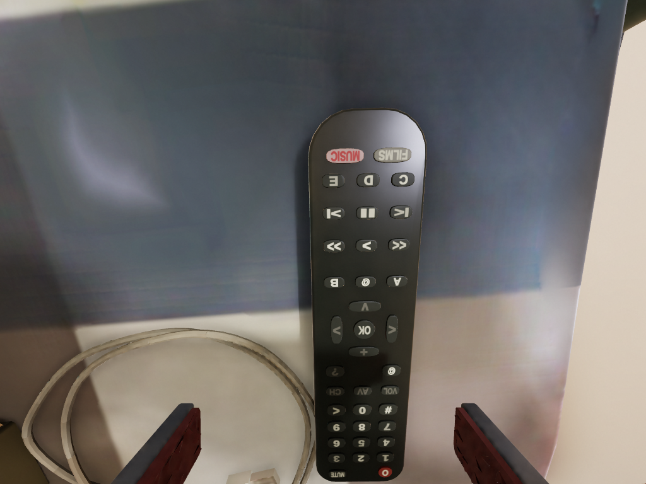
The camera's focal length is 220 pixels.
**Question:** I'd like the distance from the camera to point <387, 414>. Give it in inches. Round it.
**Answer:** 5 in

**Question:** I'd like the distance from the camera to point <407, 197>. Give it in inches. Round it.
**Answer:** 4 in

**Question:** I'd like the distance from the camera to the black remote control at <357, 278>. Give it in inches. Round it.
**Answer:** 4 in

**Question:** I'd like the distance from the camera to point <319, 333>. Give it in inches. Round it.
**Answer:** 4 in

**Question:** I'd like the distance from the camera to point <364, 126>. Give it in inches. Round it.
**Answer:** 4 in

**Question:** I'd like the distance from the camera to the white charging cable at <79, 474>. Give it in inches. Round it.
**Answer:** 6 in

**Question:** What depth would a depth sensor at the camera report for point <23, 476> (inches)? Round it.
**Answer:** 6 in

**Question:** Estimate how far from the lens point <333, 333> is. Give it in inches. Round it.
**Answer:** 4 in

